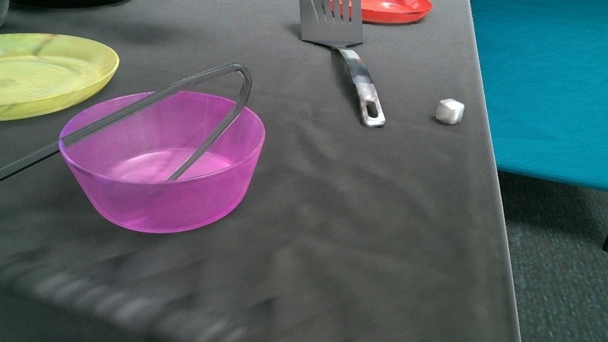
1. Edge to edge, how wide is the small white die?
2.3 cm
